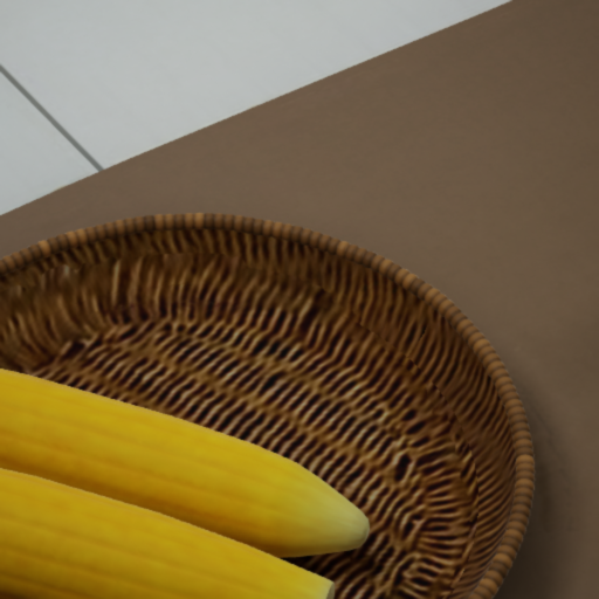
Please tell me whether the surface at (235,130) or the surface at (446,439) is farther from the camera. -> The surface at (235,130) lies farther out.
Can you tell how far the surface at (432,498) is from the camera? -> Roughly 979 mm.
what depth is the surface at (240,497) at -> About 923 mm.
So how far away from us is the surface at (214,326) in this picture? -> It's roughly 1048 mm from the lens.
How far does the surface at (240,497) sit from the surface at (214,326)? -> It's about 142 mm.
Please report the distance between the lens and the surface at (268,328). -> The camera is 1048 mm from the surface at (268,328).
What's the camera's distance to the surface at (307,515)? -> That's 924 mm.
